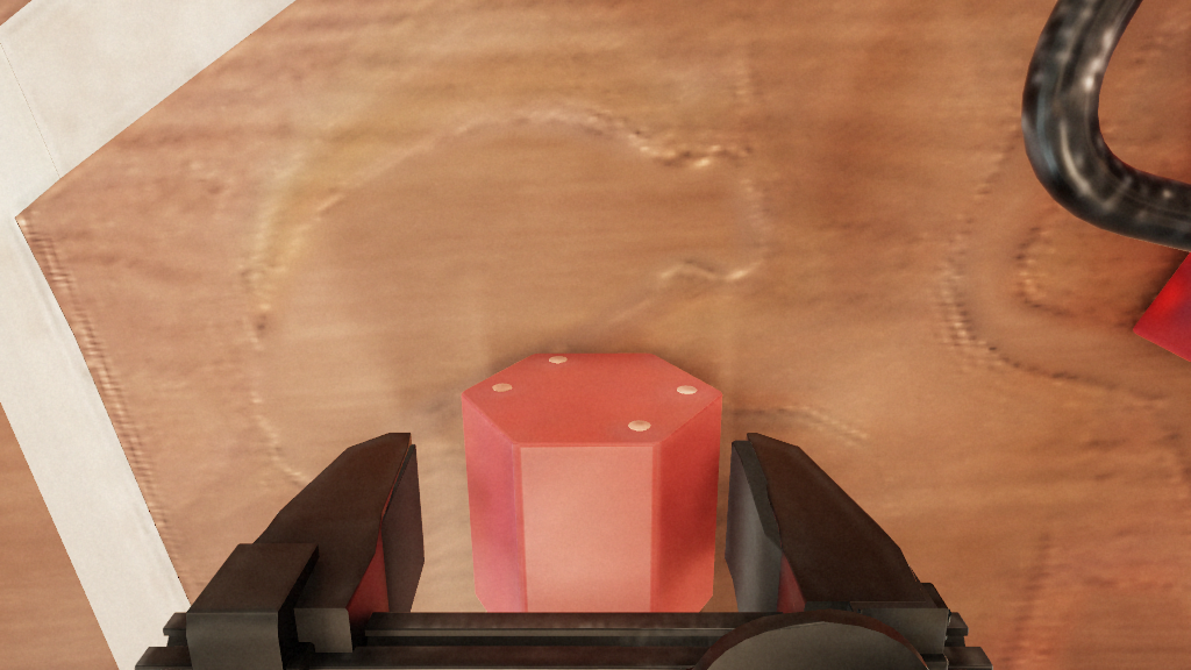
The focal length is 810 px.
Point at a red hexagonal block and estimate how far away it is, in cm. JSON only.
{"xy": [567, 432], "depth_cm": 11.9}
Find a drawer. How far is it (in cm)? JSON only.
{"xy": [1074, 118], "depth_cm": 8.8}
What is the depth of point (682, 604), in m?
0.133
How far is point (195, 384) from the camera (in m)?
0.153
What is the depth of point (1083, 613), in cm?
16.7
